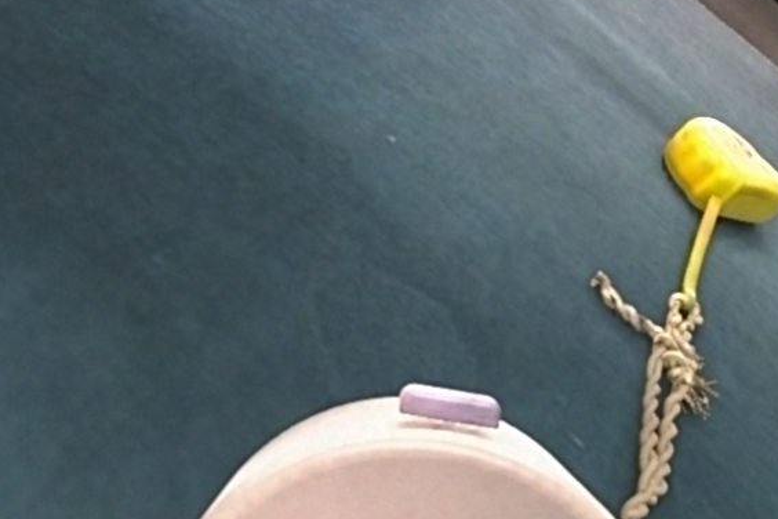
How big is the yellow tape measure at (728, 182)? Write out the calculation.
Actual size: about 8.5 cm
Endpoints: (678, 132), (766, 220)
Size in the image = sqrt((766 - 678)^2 + (220 - 132)^2) = 124 px
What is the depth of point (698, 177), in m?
0.57
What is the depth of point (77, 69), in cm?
33.7
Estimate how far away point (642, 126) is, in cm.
62.0
